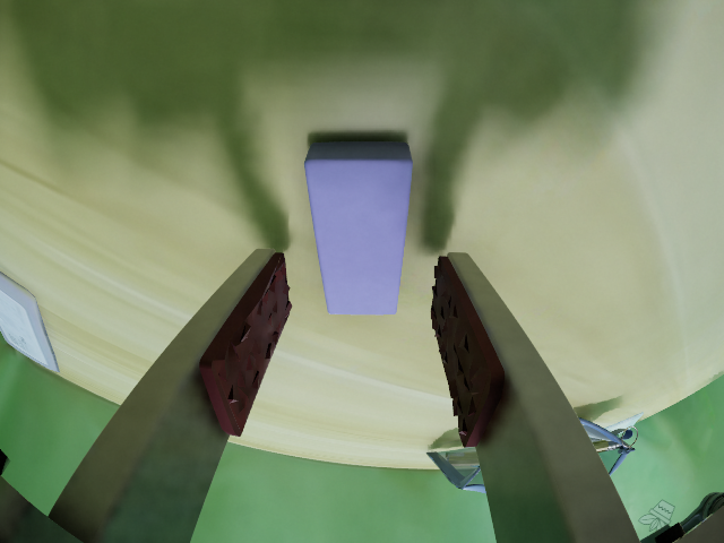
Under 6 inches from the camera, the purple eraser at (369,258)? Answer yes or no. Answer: Yes.
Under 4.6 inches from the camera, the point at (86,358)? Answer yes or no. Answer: No.
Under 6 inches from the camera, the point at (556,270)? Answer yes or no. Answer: Yes.
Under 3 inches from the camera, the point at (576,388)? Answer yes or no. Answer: No.
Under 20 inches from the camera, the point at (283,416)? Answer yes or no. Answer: Yes.
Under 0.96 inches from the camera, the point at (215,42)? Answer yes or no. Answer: No.
